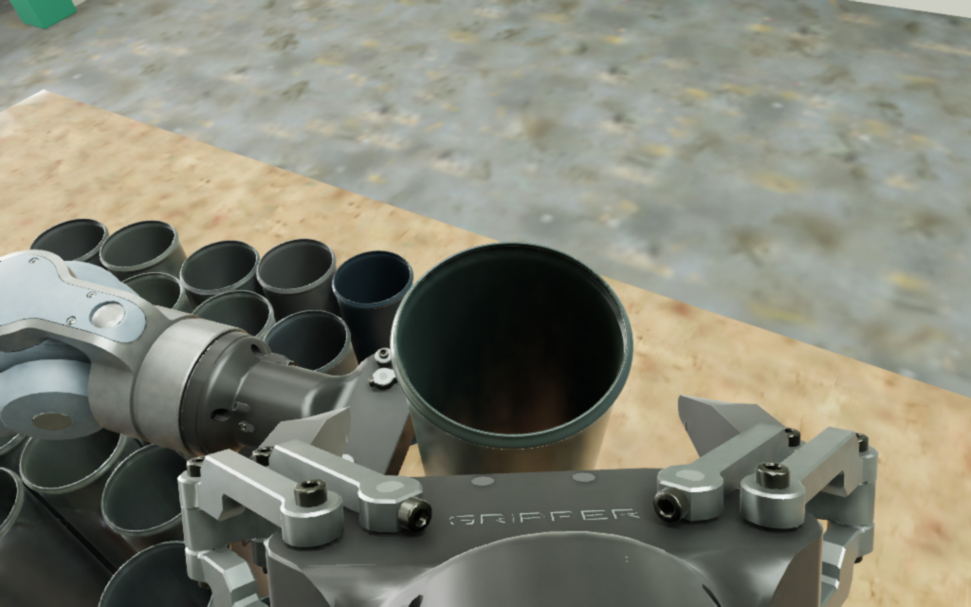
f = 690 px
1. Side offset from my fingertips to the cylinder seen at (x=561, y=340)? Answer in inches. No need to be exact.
right by 1 inch
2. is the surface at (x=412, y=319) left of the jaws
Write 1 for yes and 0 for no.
1
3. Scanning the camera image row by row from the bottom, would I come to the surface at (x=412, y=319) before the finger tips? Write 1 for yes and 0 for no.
0
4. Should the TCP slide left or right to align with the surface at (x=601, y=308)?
right
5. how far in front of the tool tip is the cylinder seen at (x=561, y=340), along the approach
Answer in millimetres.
about 88 millimetres
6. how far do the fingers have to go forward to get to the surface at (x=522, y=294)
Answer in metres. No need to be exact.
about 0.07 metres
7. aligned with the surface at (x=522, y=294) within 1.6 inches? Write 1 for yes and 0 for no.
1
